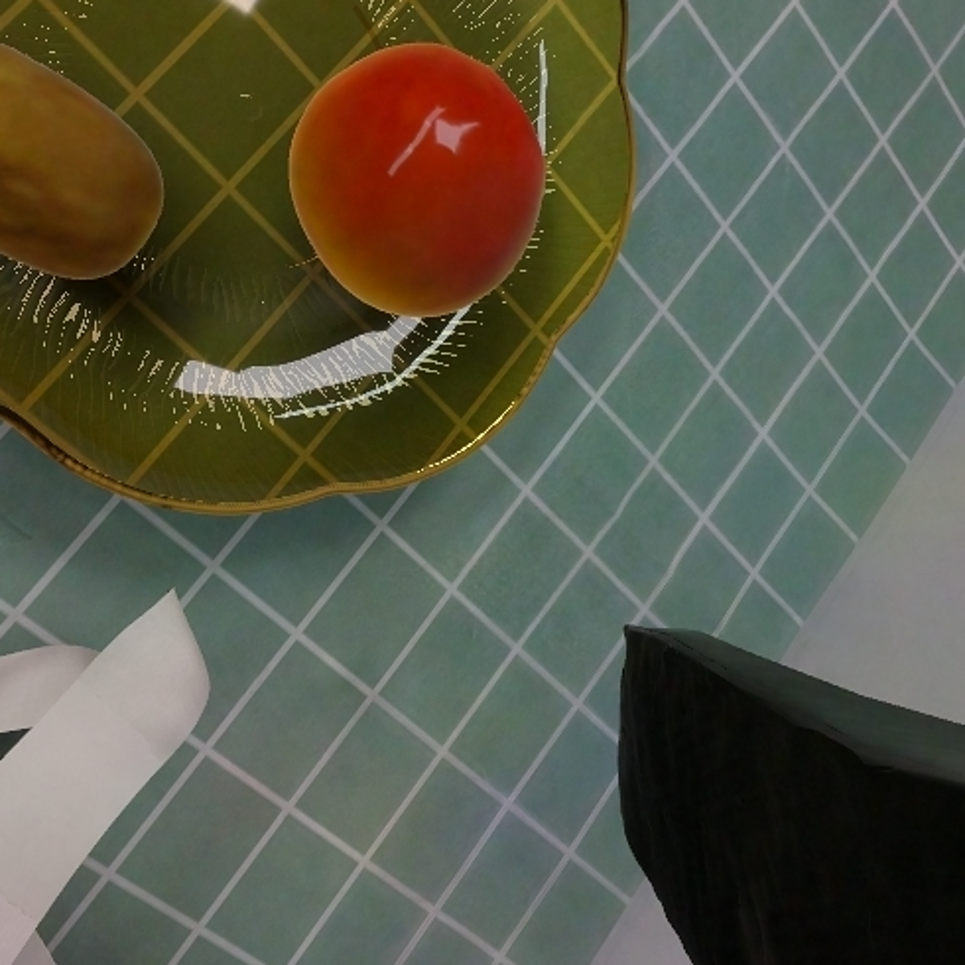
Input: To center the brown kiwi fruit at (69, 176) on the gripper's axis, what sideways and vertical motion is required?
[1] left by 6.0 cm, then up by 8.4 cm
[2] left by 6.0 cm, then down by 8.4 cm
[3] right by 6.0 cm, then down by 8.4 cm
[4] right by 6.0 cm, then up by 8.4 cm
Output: [1]
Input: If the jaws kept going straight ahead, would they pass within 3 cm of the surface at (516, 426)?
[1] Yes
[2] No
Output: [2]
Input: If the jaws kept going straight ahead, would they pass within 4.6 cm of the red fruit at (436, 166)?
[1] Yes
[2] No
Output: [2]
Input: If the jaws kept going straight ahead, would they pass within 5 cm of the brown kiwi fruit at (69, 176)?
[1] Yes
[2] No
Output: [2]
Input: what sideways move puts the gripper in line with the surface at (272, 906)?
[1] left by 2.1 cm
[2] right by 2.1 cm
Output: [1]
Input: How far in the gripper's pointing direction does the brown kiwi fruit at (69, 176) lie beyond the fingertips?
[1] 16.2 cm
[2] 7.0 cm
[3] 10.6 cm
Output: [3]
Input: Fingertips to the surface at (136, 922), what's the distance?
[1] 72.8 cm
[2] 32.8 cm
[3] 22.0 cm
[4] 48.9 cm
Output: [3]
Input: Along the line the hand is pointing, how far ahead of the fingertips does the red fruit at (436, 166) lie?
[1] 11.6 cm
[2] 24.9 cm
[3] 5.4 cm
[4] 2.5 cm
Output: [1]
